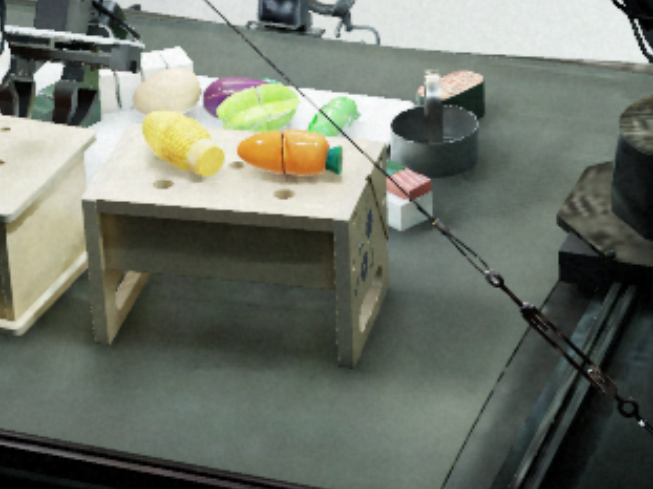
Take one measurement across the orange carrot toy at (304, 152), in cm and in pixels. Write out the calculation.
Real span ≈ 4.7 cm
Endpoints: (281, 150), (343, 158)
Apparent span = √((343 − 281)² + (158 − 150)²) = 63 px
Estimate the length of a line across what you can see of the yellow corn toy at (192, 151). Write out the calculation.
Real span ≈ 4.9 cm
Endpoints: (169, 128), (214, 173)
Apparent span = √((214 − 169)² + (173 − 128)²) = 64 px
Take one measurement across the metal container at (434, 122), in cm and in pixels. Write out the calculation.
Real span ≈ 9.2 cm
Endpoints: (434, 69), (434, 177)
Apparent span = 177 − 69 = 108 px
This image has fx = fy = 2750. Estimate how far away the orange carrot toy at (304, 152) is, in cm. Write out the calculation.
Distance from the camera = focal length × real span ÷ apparent span = 2750 × 4.7 ÷ 63 = 205.2 cm
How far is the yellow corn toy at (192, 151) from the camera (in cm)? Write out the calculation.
Distance from the camera = focal length × real span ÷ apparent span = 2750 × 4.9 ÷ 64 = 210.5 cm
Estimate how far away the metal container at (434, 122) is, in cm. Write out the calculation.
Distance from the camera = focal length × real span ÷ apparent span = 2750 × 9.2 ÷ 108 = 234.3 cm
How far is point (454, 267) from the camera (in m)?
2.198
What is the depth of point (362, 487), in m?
1.936
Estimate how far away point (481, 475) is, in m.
1.937
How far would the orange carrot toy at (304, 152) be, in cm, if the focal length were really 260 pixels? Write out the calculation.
Distance from the camera = focal length × real span ÷ apparent span = 260 × 4.7 ÷ 63 = 19.4 cm
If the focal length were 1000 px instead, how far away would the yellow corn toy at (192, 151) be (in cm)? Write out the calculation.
Distance from the camera = focal length × real span ÷ apparent span = 1000 × 4.9 ÷ 64 = 76.6 cm
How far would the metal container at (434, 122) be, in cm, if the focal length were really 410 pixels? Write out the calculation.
Distance from the camera = focal length × real span ÷ apparent span = 410 × 9.2 ÷ 108 = 34.9 cm
